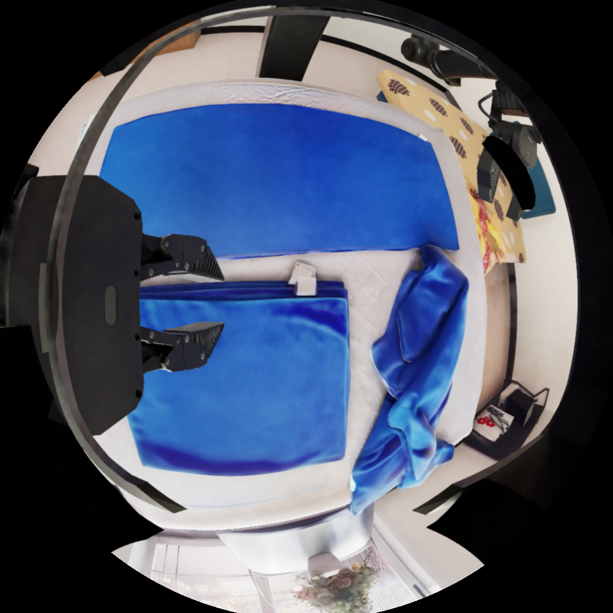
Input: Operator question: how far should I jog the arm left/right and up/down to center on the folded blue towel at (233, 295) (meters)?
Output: right by 0.002 / up by 0.008
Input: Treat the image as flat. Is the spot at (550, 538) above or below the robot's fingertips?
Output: below
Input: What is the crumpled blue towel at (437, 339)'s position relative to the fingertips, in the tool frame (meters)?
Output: right by 0.309 / down by 0.061 / forward by 0.108
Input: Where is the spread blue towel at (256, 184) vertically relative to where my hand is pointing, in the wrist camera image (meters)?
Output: up by 0.166
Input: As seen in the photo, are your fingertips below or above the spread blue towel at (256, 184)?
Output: below
